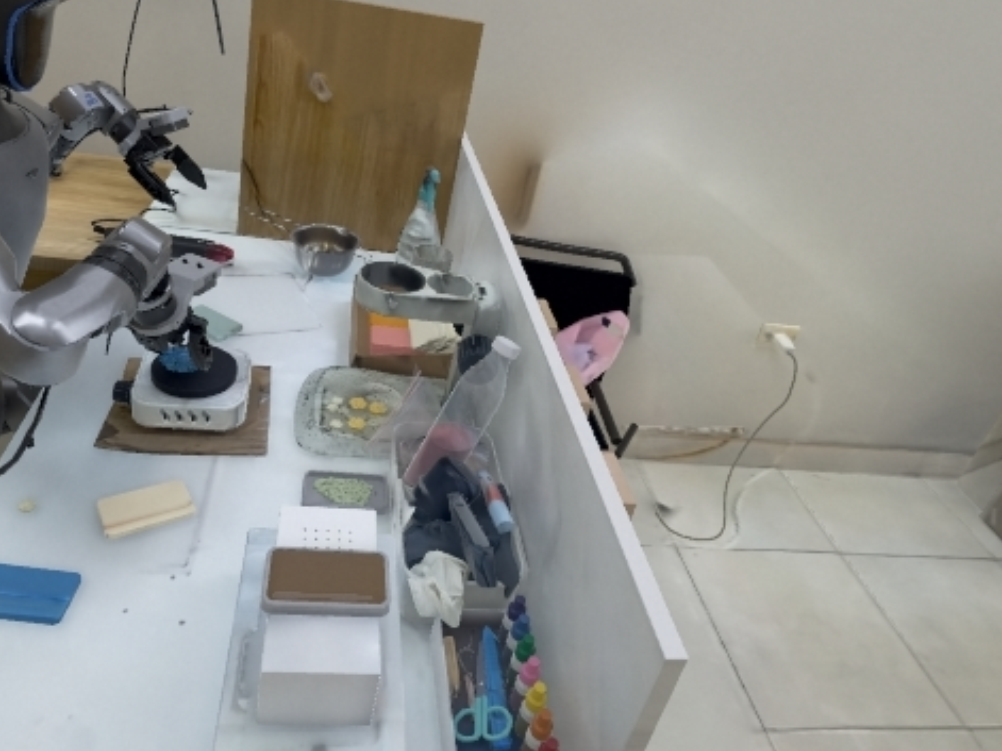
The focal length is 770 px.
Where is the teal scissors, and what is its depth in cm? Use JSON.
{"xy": [479, 703], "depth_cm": 67.7}
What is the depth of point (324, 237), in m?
1.425
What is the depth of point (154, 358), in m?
0.992
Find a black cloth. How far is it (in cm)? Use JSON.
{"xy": [415, 541], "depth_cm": 77.0}
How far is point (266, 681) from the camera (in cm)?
54.6
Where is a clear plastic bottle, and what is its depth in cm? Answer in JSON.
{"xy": [486, 396], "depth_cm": 85.5}
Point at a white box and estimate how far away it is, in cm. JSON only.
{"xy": [345, 658], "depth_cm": 56.0}
